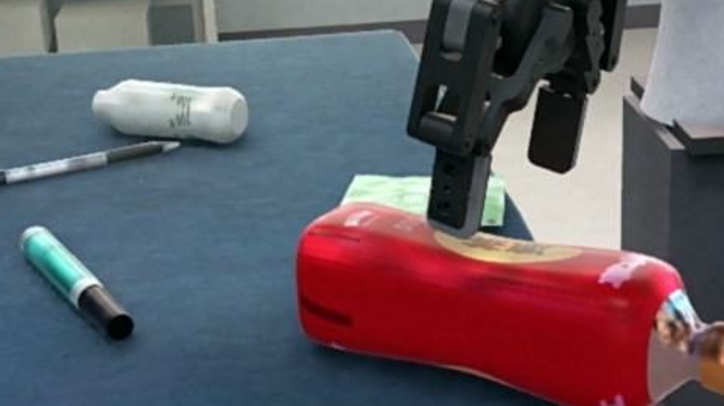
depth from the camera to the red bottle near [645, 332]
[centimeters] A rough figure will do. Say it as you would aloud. Fifty-five centimetres
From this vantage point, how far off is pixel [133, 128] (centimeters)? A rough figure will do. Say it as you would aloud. Ninety-nine centimetres
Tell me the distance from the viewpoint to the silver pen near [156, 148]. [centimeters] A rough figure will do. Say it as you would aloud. Ninety-five centimetres
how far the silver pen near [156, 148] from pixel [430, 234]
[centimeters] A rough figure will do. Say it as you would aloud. Thirty-eight centimetres
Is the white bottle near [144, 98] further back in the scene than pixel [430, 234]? Yes
